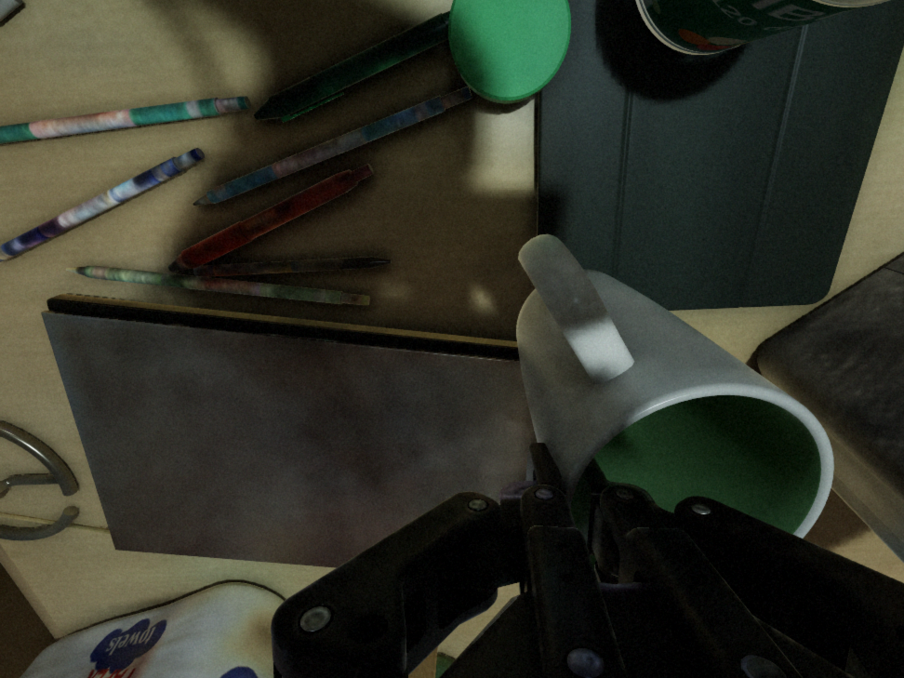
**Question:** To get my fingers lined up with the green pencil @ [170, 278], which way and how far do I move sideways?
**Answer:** left: 236 millimetres

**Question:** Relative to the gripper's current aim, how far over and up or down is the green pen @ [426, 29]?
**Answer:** left: 57 millimetres, up: 195 millimetres

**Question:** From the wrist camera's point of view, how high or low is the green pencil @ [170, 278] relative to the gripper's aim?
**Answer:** up: 63 millimetres

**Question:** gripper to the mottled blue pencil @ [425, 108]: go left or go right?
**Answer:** left

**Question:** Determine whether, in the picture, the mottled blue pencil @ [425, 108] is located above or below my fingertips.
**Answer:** above

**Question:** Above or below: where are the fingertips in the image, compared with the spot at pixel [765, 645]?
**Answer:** above

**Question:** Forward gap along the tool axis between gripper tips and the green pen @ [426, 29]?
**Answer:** approx. 107 millimetres

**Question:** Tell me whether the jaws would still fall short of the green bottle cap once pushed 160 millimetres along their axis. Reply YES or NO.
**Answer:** NO

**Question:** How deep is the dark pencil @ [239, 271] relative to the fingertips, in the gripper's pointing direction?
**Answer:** approx. 145 millimetres

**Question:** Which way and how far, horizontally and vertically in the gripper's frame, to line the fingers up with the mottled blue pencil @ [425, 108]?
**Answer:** left: 60 millimetres, up: 160 millimetres

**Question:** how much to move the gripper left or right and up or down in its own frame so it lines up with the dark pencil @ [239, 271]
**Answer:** left: 189 millimetres, up: 68 millimetres

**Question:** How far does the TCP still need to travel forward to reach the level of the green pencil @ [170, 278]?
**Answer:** approx. 145 millimetres

